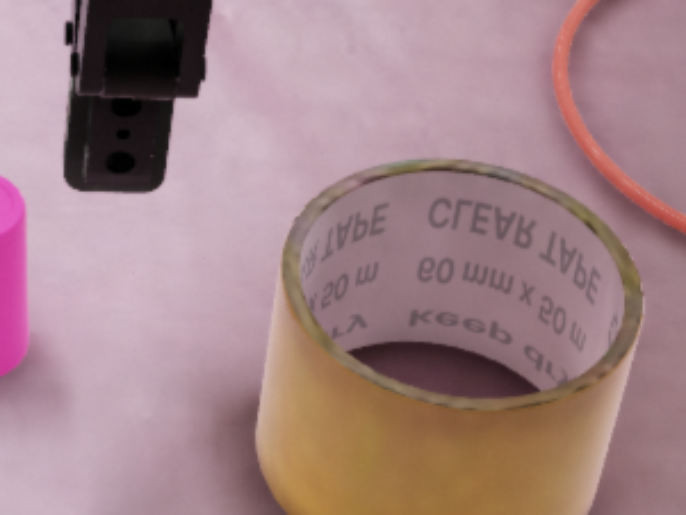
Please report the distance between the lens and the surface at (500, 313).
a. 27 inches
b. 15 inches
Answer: a. 27 inches
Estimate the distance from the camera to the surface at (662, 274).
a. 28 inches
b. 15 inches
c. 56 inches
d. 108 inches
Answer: a. 28 inches
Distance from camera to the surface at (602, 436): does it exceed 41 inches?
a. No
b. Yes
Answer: a. No
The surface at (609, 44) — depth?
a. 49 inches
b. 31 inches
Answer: b. 31 inches
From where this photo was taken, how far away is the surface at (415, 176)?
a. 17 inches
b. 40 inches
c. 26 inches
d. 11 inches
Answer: c. 26 inches
